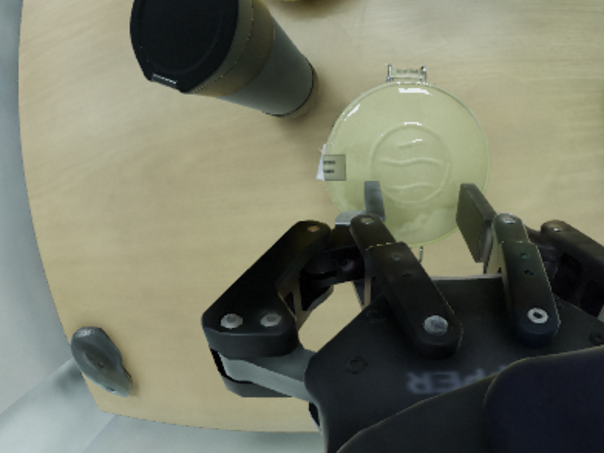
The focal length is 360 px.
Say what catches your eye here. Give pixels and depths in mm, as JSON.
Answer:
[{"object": "black tumbler", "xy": [289, 81], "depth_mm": 236}]

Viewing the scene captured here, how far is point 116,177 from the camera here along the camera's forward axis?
1.343ft

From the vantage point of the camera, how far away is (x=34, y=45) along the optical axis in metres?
0.399

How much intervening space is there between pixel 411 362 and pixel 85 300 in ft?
1.736

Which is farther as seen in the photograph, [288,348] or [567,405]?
[288,348]

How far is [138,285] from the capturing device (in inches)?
17.20

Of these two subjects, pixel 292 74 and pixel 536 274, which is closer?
pixel 536 274

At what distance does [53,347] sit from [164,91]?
1.536 feet

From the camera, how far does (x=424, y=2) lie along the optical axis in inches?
11.88

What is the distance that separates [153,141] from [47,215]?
23.3 centimetres

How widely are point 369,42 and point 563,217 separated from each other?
11.13 inches

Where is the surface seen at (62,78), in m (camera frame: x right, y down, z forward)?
(-0.341, -0.189, 0.399)

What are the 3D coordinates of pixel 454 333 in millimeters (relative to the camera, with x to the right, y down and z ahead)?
(32, 24, 71)

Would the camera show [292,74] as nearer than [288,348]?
No

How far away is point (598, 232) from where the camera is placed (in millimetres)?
317

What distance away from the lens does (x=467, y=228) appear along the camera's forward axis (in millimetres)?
148

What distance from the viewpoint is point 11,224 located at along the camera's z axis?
449 mm

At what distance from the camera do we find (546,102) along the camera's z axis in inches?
11.80
